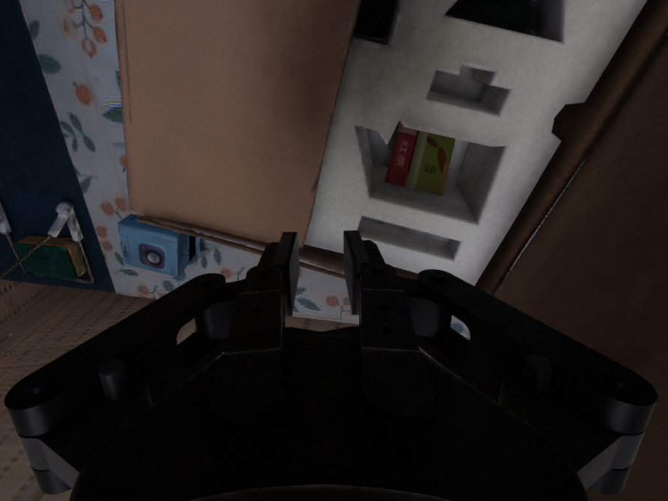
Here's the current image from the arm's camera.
tool tip to the green tea sachet located at column 420, row 172, in tool frame
Measure in mm.
right by 92, then up by 9, then forward by 161

To reach the red tea sachet located at column 393, row 169, how far do I go left or right, up or down, forward or back? Measure in mm.
right by 67, then up by 11, then forward by 162

Give the depth of point column 548, row 277 relative to the camera. Measure in mm. Just the number.
205

